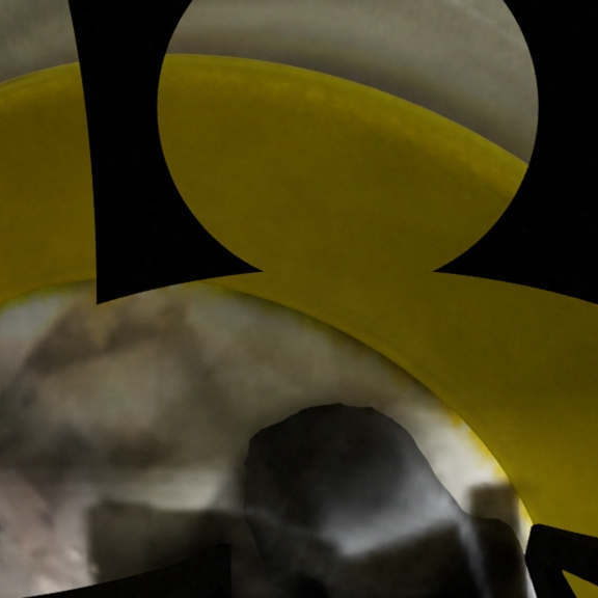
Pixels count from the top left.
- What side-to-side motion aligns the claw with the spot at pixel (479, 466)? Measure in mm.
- Right by 32 mm.
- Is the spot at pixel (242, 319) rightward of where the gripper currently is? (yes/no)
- No.
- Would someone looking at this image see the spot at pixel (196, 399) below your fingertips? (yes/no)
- No.
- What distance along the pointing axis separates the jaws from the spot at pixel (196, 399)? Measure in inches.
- Approx. 0.4 in.
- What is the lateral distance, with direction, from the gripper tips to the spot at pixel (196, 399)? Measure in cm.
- Left by 5.6 cm.
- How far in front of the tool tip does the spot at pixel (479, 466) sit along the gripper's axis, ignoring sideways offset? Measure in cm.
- Approx. 1.9 cm.
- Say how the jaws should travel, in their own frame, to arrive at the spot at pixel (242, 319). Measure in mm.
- Left by 44 mm; up by 70 mm; forward by 23 mm.
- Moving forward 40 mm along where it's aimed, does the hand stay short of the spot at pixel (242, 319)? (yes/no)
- No.
